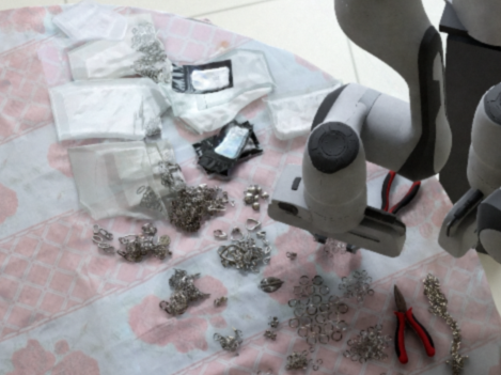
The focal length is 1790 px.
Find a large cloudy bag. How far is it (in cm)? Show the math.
Location: (125, 171)
Edge pixels: (78, 192), (152, 175)
Size in the image = sqrt((152 - 78)**2 + (192 - 175)**2) = 76 px
Physical size ~ 11.7 cm
Depth = focal length * physical size / size in the image = 1790 * 11.7 / 76 = 275.6 cm
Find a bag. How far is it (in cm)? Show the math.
Location: (114, 28)
Edge pixels: (51, 19), (126, 19)
Size in the image = 126 - 51 = 75 px
Physical size ~ 12.1 cm
Depth = focal length * physical size / size in the image = 1790 * 12.1 / 75 = 288.8 cm
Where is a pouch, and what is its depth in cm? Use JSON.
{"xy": [229, 134], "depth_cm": 271.8}
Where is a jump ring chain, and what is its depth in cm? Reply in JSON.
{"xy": [433, 291], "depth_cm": 259.3}
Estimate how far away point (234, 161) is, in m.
2.69
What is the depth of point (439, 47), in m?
2.32
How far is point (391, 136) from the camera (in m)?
2.41
